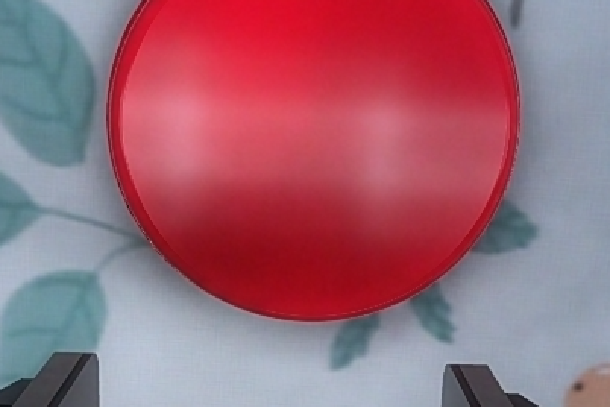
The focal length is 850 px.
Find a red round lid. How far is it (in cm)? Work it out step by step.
Pixel: (242, 94)
Opposite edges: (106, 114), (520, 114)
Apparent span = 520 - 106 = 414 px
Actual span ≈ 9.3 cm
Depth = focal length · actual span / apparent span = 850 · 9.3 / 414 = 19.1 cm
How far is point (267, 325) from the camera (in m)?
0.216
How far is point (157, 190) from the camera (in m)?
0.194
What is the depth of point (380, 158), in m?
0.192
